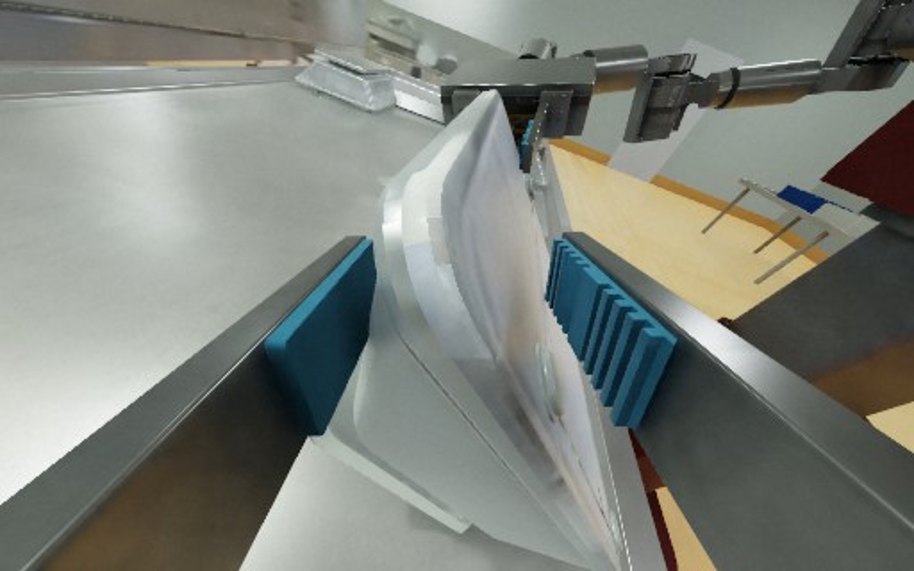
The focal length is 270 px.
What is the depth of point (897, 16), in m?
0.376
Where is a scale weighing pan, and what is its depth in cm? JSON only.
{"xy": [356, 63], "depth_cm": 91.9}
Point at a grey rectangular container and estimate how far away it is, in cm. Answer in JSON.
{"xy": [468, 264], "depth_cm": 5.0}
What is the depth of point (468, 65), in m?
0.305
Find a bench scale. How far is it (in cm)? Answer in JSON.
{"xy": [373, 99], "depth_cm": 96.5}
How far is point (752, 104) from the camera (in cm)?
45.9
